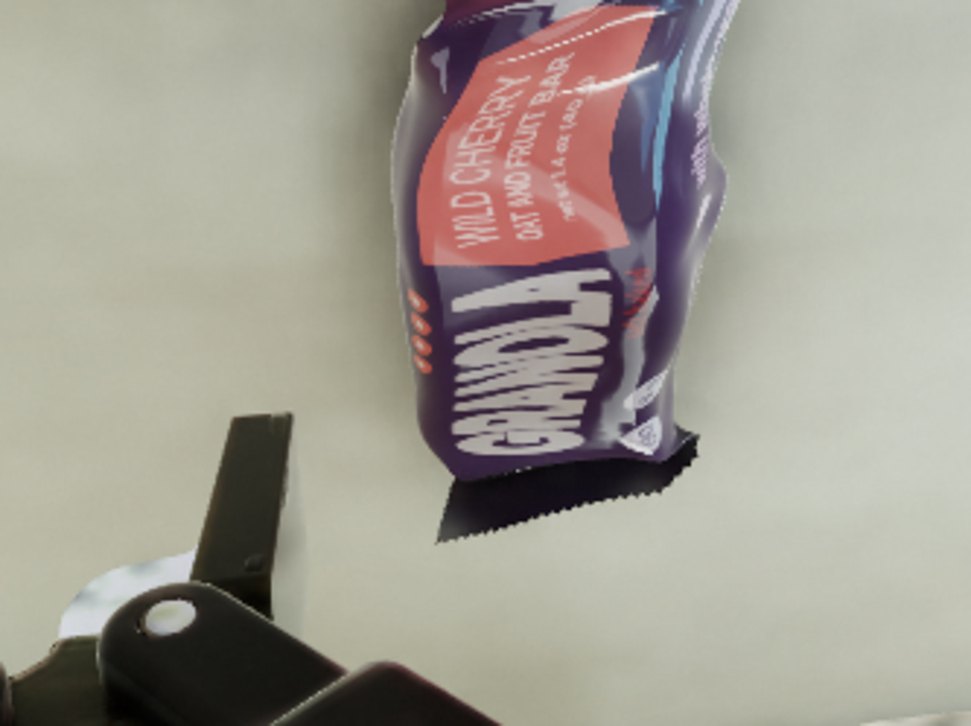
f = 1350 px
in-plane offset from the tool axis to the point at (829, 252): 3.7 centimetres to the right and 0.6 centimetres up.
sensor-to-point at (829, 252) distance: 20.8 centimetres.
the point at (272, 269) offset left or right of the jaws: 4.8 centimetres to the left.
the point at (272, 269) depth along approach from the gripper tips: 3.5 centimetres.
